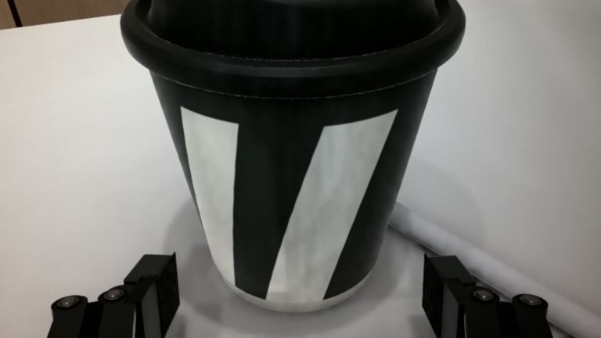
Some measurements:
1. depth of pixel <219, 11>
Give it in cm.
Roughly 10.0 centimetres.
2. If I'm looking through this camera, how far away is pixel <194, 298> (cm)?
Roughly 16.7 centimetres.
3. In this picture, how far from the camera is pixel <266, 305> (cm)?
Roughly 16.2 centimetres.
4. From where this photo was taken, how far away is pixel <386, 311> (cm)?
Roughly 16.2 centimetres.
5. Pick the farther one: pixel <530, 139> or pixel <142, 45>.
Pixel <530, 139>.
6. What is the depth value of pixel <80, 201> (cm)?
Roughly 20.9 centimetres.
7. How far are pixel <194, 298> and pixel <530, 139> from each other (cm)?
Roughly 18.2 centimetres.
